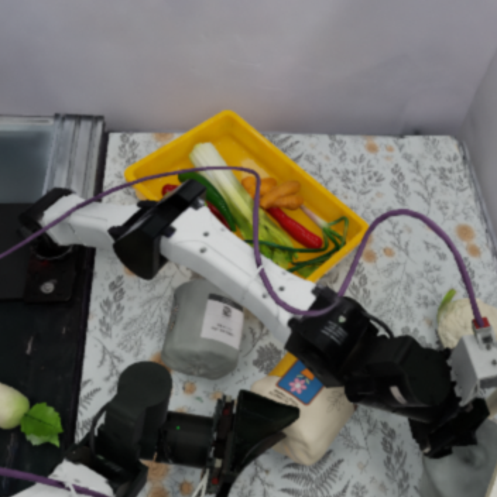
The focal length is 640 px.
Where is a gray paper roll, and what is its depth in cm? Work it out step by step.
Location: (191, 339)
Opposite edges: (169, 321), (242, 336)
Apparent size = sqrt((242 - 169)^2 + (336 - 321)^2) = 75 px
Physical size: about 10.9 cm
Distance from the camera = focal length * physical size / apparent size = 640 * 10.9 / 75 = 93.0 cm
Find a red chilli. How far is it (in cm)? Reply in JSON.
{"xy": [295, 229], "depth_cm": 112.8}
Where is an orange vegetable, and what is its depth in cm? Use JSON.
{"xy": [280, 198], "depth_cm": 115.3}
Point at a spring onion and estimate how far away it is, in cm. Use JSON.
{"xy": [331, 232], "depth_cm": 114.6}
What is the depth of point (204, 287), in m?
0.95
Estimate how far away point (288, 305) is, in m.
0.68
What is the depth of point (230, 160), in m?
1.23
